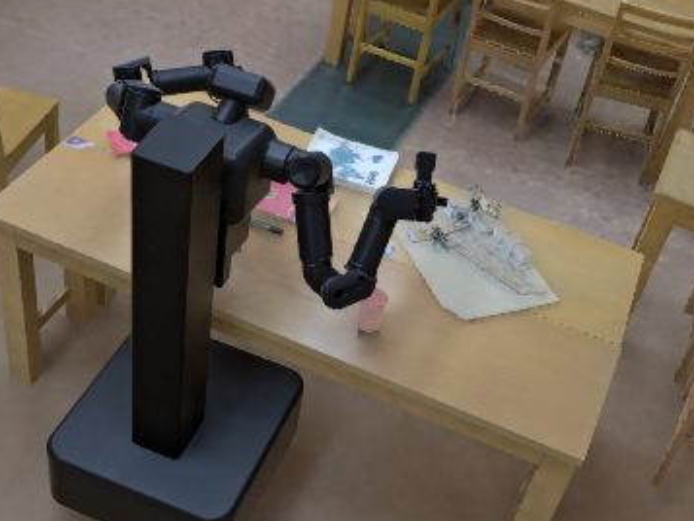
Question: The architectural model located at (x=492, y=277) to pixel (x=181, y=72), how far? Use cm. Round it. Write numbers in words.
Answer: One hundred seven centimetres.

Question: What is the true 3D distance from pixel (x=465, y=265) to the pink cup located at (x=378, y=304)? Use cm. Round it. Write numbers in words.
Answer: Thirty-eight centimetres.

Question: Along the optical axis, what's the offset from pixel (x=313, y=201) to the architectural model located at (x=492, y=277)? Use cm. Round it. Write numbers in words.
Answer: Fifty-two centimetres.

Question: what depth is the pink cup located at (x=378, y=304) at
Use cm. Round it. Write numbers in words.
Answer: Two hundred seventy-three centimetres.

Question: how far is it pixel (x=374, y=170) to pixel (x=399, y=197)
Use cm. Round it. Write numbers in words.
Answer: Eighty-one centimetres.

